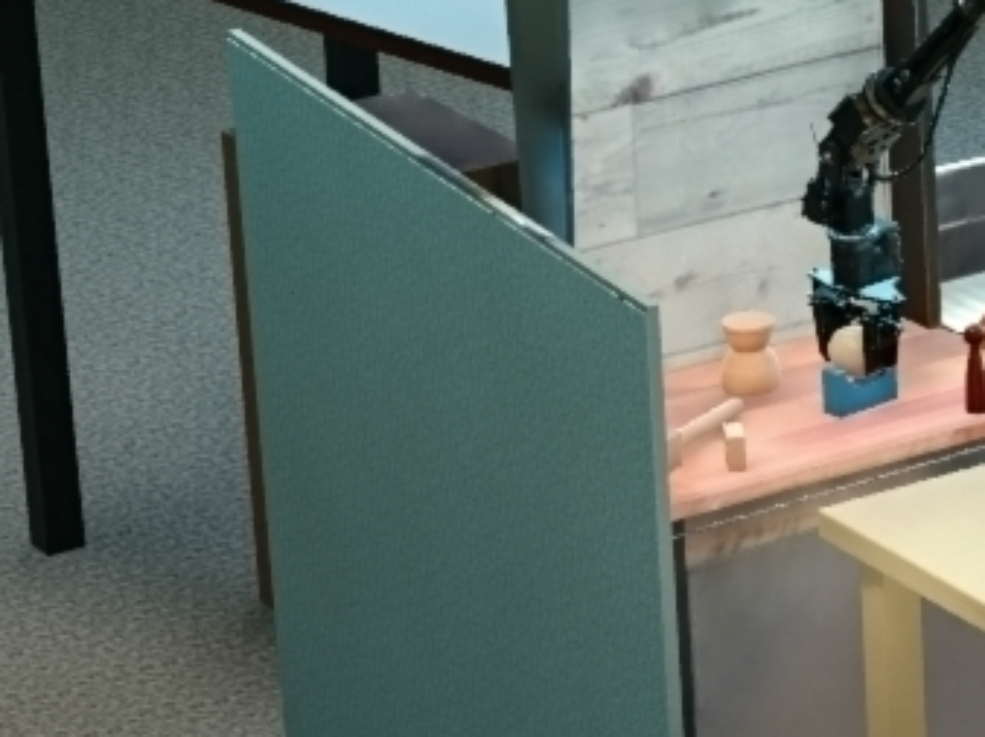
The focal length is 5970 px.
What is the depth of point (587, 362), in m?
4.251
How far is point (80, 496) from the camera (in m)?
5.737
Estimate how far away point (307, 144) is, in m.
4.681
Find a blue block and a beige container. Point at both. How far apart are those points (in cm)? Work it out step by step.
Blue block: at (834, 391), depth ~ 448.1 cm
Beige container: at (756, 374), depth ~ 453.4 cm
Difference across the image ~ 5.9 cm
Depth difference = 453.4 - 448.1 = 5.3 cm
Straight-line distance = sqrt(difference across the image**2 + depth difference**2) = sqrt(5.9**2 + 5.3**2) = 7.9 cm
